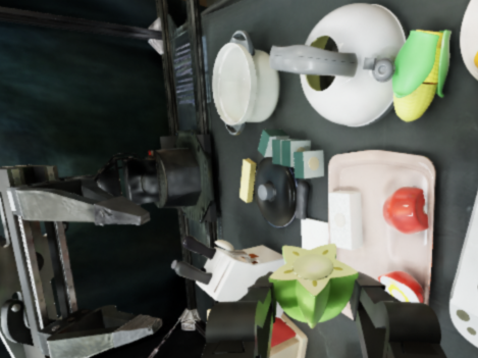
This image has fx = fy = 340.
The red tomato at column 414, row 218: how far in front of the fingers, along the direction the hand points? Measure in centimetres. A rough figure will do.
Approximately 14 cm.
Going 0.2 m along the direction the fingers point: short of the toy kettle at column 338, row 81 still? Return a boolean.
False
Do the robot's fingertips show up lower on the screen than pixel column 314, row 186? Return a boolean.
True.
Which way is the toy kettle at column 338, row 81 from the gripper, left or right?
Right.
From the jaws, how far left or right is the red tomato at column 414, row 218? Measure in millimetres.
113 mm right.
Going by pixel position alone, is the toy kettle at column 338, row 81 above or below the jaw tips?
Above.
